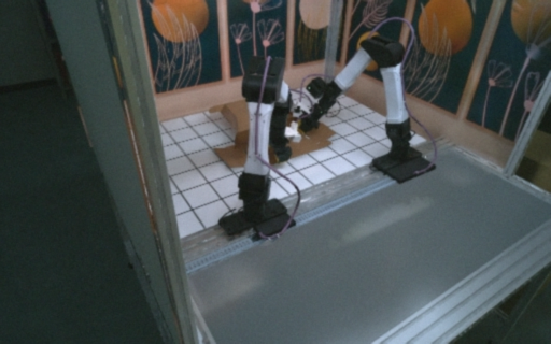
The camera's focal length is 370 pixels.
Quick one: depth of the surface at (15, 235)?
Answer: approximately 6.9 ft
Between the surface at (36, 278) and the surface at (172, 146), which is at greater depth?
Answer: the surface at (36, 278)
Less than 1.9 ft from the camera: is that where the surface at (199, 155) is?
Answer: no
